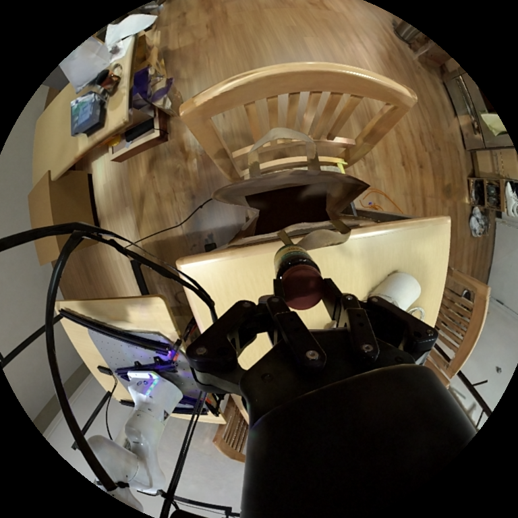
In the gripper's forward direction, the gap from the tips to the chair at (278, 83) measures 5.8 inches.
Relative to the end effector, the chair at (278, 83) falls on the left.
